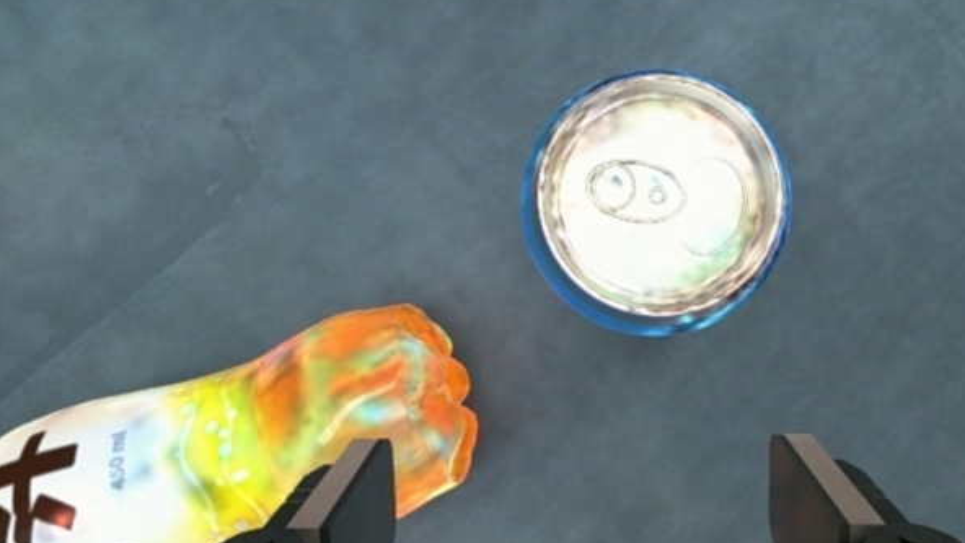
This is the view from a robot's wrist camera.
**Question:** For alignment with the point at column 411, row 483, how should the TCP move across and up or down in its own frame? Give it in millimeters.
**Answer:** 49 left, then 34 down

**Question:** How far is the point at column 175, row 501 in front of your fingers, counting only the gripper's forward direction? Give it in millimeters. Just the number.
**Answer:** 63

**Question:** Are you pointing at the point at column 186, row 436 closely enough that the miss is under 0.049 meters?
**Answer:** No

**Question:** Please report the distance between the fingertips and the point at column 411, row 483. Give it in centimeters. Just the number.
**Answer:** 8.9

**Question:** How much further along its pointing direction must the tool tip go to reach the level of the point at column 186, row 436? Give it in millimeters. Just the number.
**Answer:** 69

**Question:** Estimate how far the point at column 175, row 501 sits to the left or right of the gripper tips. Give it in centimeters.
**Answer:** 11.9 left

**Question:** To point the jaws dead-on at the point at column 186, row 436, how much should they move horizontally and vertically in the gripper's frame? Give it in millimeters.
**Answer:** 117 left, then 21 down

